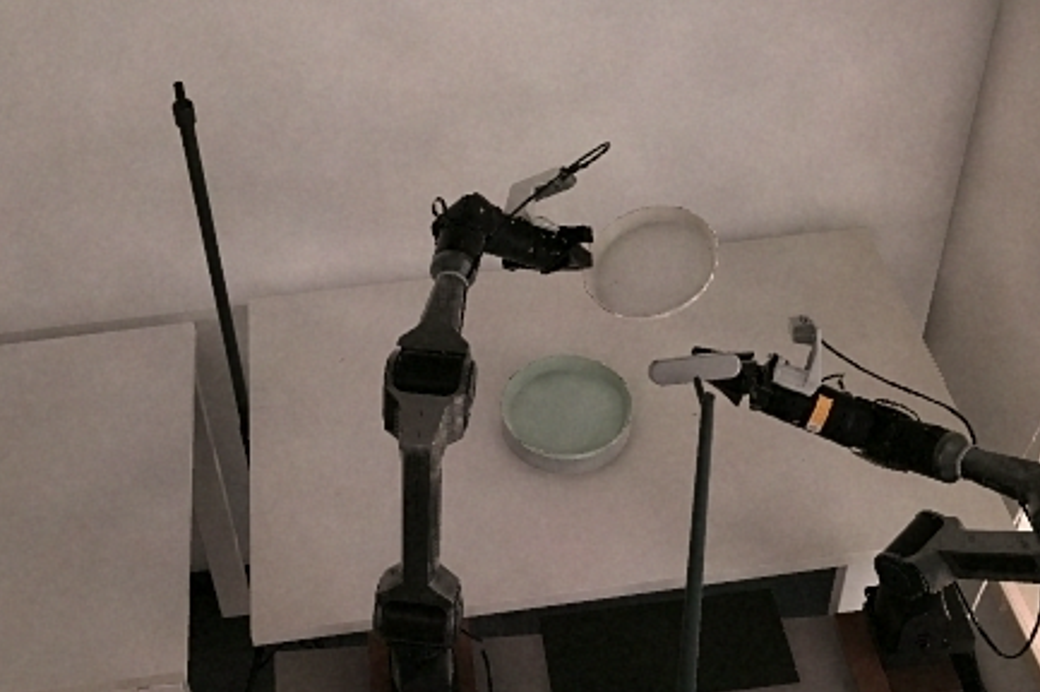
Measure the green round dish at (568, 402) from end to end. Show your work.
True size ≈ 18.2 cm
Edge pixels: (501, 407), (631, 407)
Size in pixels = 631 - 501 = 130 px
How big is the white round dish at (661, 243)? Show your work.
True size ≈ 17.1 cm
Edge pixels: (593, 263), (717, 263)
Size in pixels = 717 - 593 = 124 px
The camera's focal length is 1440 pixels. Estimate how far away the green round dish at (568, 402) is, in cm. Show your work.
Distance = focal length · true size / size in pixels = 1440 · 18.2 / 130 = 201.6 cm
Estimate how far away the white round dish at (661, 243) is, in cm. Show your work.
Distance = focal length · true size / size in pixels = 1440 · 17.1 / 124 = 198.6 cm
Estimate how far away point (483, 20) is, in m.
1.992
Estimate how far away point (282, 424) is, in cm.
207.2
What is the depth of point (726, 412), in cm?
205.8
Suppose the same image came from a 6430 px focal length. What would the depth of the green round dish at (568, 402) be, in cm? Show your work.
Distance = focal length · true size / size in pixels = 6430 · 18.2 / 130 = 900.2 cm
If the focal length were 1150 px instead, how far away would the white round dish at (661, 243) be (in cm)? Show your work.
Distance = focal length · true size / size in pixels = 1150 · 17.1 / 124 = 158.6 cm
